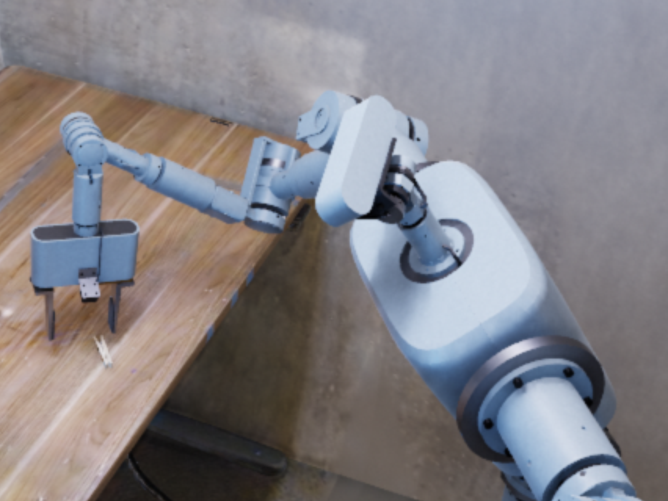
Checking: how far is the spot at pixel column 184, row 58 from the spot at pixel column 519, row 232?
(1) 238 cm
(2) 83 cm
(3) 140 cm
3
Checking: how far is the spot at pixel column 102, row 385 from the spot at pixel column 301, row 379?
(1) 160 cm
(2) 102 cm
2
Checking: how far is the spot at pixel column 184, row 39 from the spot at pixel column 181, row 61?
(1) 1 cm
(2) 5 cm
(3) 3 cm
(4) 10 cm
2
